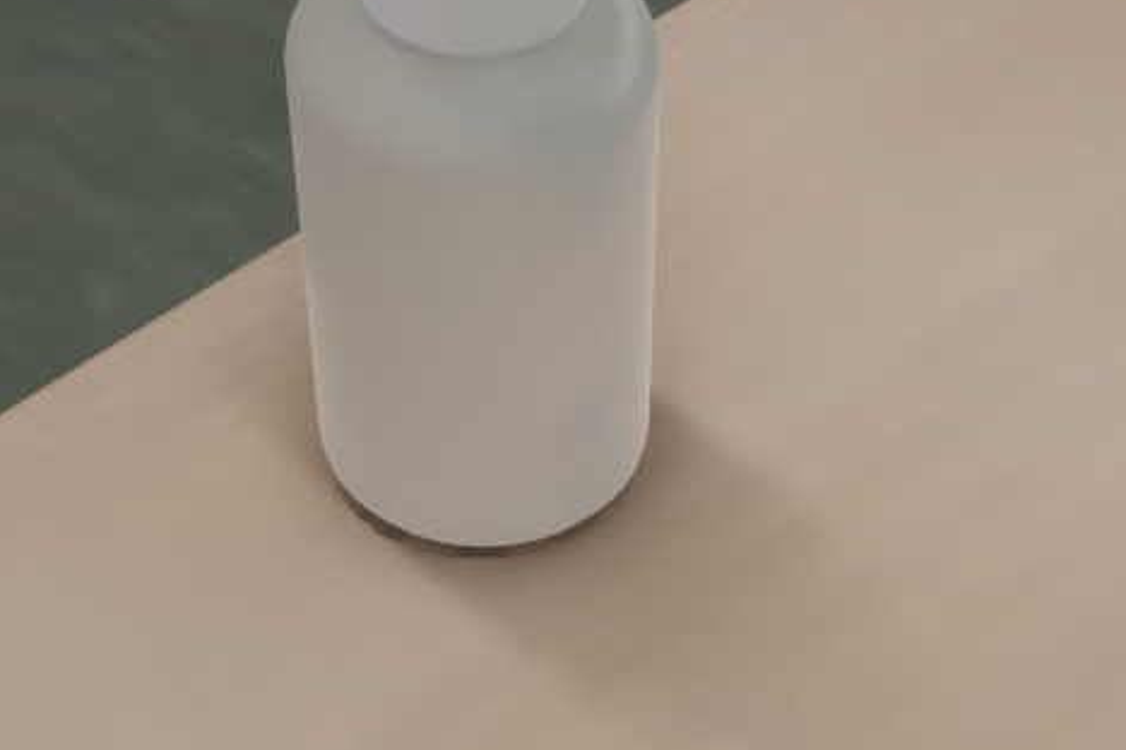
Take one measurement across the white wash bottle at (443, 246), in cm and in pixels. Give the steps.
Real size ≈ 4.9 cm
Opposite edges: (303, 245), (654, 248)
Size in pixels = sqrt((654 - 303)^2 + (248 - 245)^2) = 351 px
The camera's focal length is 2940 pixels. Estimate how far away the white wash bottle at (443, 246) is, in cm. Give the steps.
Distance from the camera = focal length * real size / size in pixels = 2940 * 4.9 / 351 = 41.0 cm
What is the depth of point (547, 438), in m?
0.430
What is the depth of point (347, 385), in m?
0.428
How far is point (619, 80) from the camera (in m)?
0.393
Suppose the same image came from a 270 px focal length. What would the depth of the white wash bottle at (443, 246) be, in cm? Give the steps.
Distance from the camera = focal length * real size / size in pixels = 270 * 4.9 / 351 = 3.8 cm
